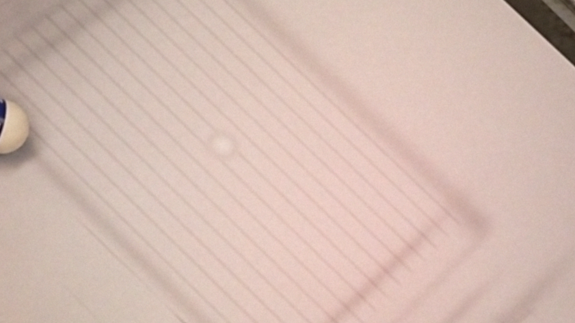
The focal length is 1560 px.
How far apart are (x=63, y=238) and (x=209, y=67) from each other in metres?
0.12

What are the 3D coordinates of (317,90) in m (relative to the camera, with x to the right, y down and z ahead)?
(0.016, -0.037, 0.819)

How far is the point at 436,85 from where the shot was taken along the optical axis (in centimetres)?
84.0

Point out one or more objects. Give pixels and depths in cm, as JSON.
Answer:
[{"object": "white shuttlecock", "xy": [0, 129], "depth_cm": 73.6}]

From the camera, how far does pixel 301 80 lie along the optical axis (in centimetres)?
81.9

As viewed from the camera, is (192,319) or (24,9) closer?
(192,319)

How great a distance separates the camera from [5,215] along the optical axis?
744 mm

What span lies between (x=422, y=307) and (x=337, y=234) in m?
0.06

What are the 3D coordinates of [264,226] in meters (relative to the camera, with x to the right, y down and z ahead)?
(-0.012, 0.032, 0.776)

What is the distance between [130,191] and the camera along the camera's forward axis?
2.512 ft

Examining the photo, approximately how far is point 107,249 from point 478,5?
0.26m

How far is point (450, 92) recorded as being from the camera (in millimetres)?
840

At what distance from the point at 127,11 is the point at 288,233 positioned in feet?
0.47

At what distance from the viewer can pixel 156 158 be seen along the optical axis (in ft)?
2.55

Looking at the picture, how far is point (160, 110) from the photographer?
789mm

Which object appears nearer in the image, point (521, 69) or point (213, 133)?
point (213, 133)

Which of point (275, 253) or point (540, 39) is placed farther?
point (540, 39)

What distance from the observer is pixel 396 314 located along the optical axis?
2.539 feet
